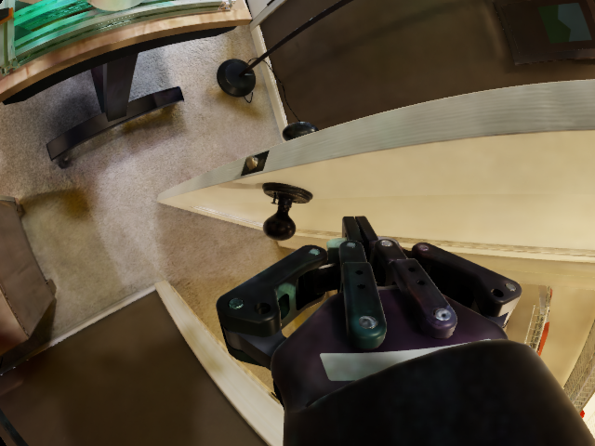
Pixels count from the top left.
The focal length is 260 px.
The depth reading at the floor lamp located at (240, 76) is 117.5 centimeters.
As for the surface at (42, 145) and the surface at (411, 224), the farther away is the surface at (42, 145).
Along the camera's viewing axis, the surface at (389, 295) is 9.2 centimeters out.
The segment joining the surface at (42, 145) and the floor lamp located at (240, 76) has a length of 98.7 centimeters.
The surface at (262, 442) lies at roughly 28.1 centimeters from the camera.
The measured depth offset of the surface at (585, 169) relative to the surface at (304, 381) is 3.0 centimeters.
